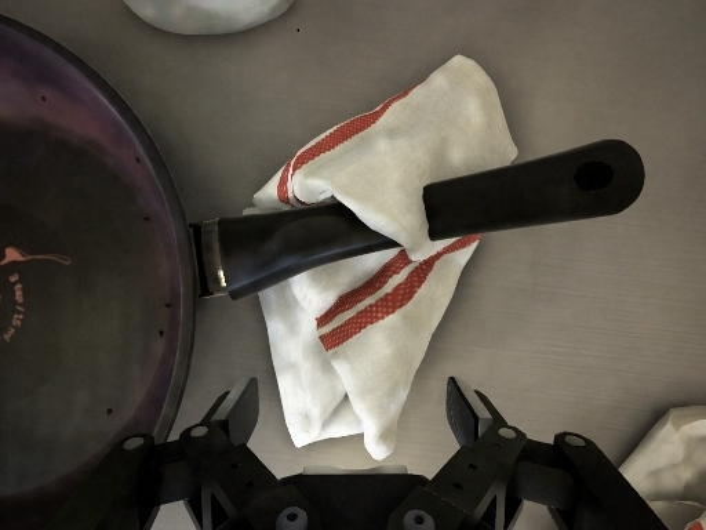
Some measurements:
delta to point x=503, y=392 (gripper frame) - right: 9.3 centimetres, down: 2.7 centimetres and forward: 3.9 centimetres
distance from fingertips to point x=634, y=366 - 17.8 centimetres
gripper tip distance to point x=691, y=371 - 21.1 centimetres
